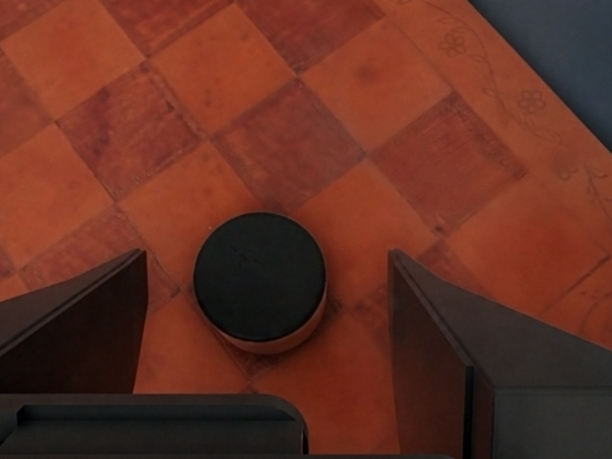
[request] Estimate depth: the surface at <304, 351>. I need it in centimeters.
[reply] About 18.3 centimetres.
[request] How far is the surface at <139, 457> from me, looking through this camera, in centimeters?
[reply] About 6.8 centimetres.
[request] What's the depth to the surface at <162, 437>, in centimeters?
[reply] About 7.5 centimetres.
[request] Which one is closer to the lens, the black cylinder located at <271, 280> or the surface at <515, 6>, in this image?
[reply] The black cylinder located at <271, 280>.
[request] Could you estimate how far the surface at <48, 135> is from the camera, in centimeters?
[reply] About 20.1 centimetres.
